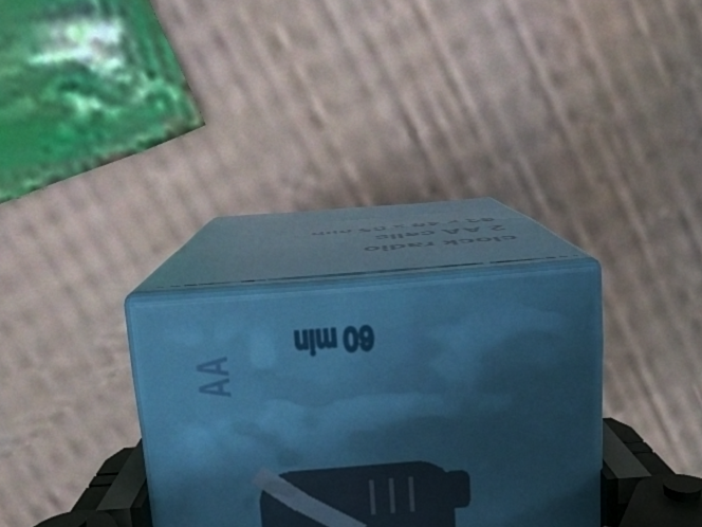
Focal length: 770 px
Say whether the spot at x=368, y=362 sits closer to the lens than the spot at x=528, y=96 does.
Yep.

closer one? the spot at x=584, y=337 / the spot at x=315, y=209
The spot at x=584, y=337, I think.

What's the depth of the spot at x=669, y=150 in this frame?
Its depth is about 24 cm.

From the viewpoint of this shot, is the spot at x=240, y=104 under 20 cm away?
Nope.

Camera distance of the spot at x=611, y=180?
Roughly 24 cm from the viewpoint.

